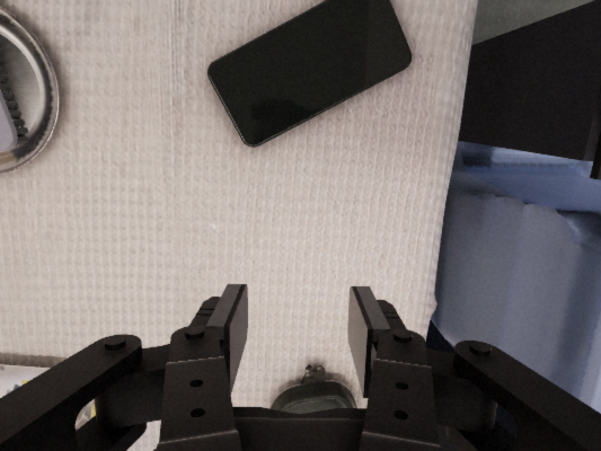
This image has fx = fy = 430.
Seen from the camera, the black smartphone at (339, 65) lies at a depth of 34.9 centimetres.
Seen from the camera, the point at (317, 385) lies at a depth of 41.5 centimetres.
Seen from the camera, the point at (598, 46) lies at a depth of 37.5 centimetres.
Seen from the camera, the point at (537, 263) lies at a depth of 49.3 centimetres.
